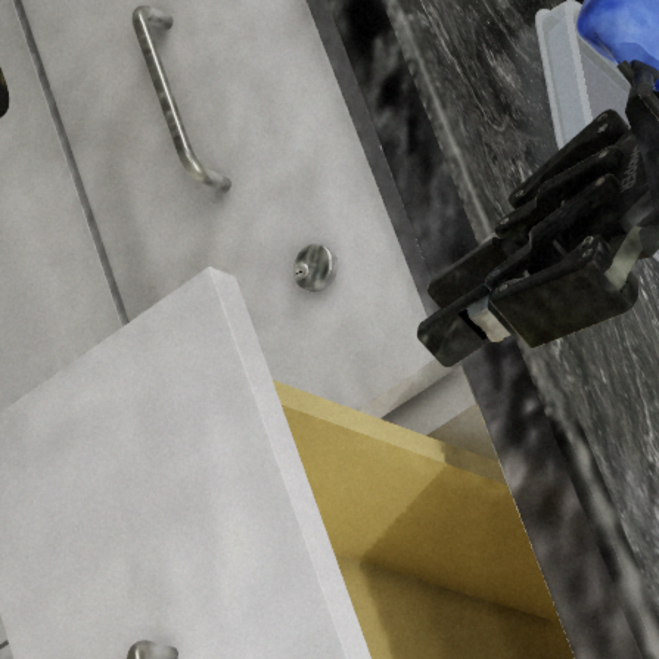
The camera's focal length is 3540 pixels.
Input: What's the camera depth reading for the surface at (466, 213)? Use meters. Leave out the unit.
Output: 1.64
Input: Where along the depth axis is the surface at (239, 272), counting from the camera? Use meters. Leave out the unit.
Output: 1.73
Input: I want to know how far the surface at (27, 560) is from the camera. Use meters. Leave out the unit.
Output: 1.53
